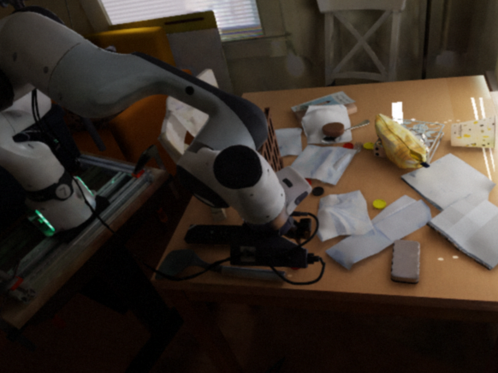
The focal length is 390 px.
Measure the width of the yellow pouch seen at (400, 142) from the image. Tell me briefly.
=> Something like 93 mm.
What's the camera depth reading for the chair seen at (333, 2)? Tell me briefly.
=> Somewhere near 1839 mm.
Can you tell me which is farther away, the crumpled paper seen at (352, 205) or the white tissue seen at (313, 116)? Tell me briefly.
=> The white tissue is deeper.
